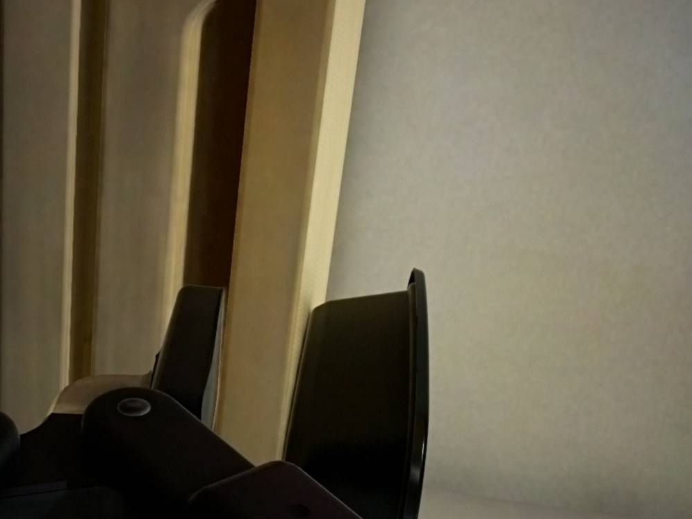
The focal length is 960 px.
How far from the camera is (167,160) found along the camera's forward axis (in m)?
0.251

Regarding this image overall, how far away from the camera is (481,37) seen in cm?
79.1

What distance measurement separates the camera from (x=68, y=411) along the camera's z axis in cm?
12.0

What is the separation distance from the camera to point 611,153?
81.5 cm

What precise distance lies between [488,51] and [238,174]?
43.9 centimetres

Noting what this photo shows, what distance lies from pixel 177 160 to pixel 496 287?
0.629m

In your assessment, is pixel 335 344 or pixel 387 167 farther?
pixel 387 167

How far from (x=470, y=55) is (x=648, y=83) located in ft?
0.487

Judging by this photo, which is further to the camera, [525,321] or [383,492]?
[525,321]

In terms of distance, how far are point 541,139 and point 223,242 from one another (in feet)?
1.590

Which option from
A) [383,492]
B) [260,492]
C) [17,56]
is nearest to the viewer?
[260,492]

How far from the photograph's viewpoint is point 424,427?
302mm

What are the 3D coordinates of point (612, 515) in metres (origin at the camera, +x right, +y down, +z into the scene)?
(0.252, 0.242, 0.913)

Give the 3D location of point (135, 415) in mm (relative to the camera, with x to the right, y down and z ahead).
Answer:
(-24, 18, 109)

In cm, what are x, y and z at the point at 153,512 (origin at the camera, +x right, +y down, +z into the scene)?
(-2.0, 2.6, 9.9)

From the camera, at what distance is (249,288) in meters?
0.283

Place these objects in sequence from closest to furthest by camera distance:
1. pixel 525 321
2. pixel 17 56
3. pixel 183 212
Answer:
pixel 17 56 < pixel 183 212 < pixel 525 321

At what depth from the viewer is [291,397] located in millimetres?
336

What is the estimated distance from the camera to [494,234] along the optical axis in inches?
33.01

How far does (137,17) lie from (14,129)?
0.045 m

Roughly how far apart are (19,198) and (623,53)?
640 millimetres

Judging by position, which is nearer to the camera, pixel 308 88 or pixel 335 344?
pixel 308 88

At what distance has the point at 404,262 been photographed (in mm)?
849
